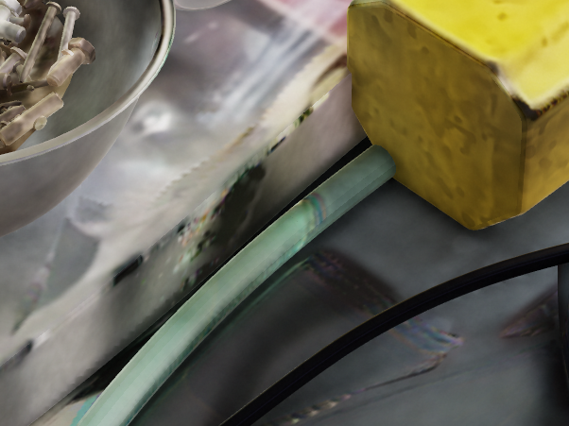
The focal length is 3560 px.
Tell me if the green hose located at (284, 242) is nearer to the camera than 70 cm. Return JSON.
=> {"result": false}
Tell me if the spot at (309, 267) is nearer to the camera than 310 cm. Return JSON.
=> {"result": true}
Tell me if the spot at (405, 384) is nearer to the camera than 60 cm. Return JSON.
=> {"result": false}
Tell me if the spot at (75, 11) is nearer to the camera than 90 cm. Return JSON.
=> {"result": false}
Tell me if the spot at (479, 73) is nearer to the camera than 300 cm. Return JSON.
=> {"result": true}
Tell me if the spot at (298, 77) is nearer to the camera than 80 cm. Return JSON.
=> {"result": false}
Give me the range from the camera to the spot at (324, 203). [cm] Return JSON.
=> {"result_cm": 138}
